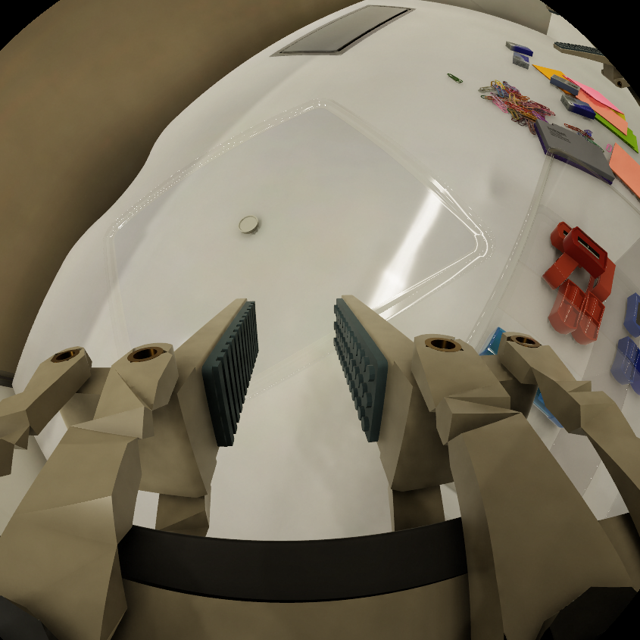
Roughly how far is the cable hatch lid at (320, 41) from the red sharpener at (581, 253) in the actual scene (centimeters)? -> 54.4 centimetres.
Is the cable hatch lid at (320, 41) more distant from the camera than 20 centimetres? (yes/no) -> Yes.
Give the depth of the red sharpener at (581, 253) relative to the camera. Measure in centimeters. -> 13.9 centimetres.
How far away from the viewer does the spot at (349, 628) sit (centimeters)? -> 1.0 centimetres.
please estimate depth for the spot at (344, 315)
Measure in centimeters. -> 8.6 centimetres.
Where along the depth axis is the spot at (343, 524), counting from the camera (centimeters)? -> 14.4 centimetres.
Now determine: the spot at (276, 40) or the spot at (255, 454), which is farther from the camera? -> The spot at (276, 40).
